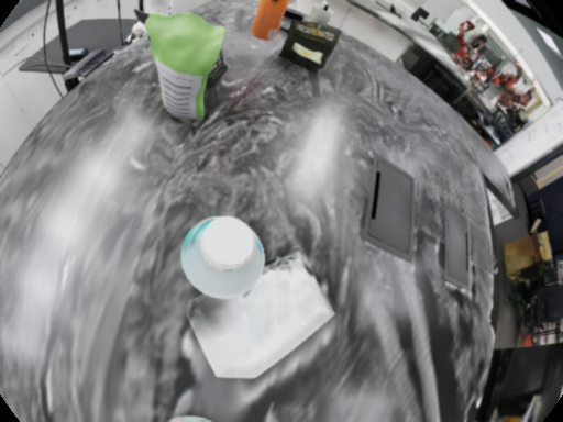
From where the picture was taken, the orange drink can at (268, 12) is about 38.9 centimetres away.
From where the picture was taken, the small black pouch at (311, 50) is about 50.0 centimetres away.
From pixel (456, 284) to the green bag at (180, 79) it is 70.2 centimetres.
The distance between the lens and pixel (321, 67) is 53.6 centimetres.
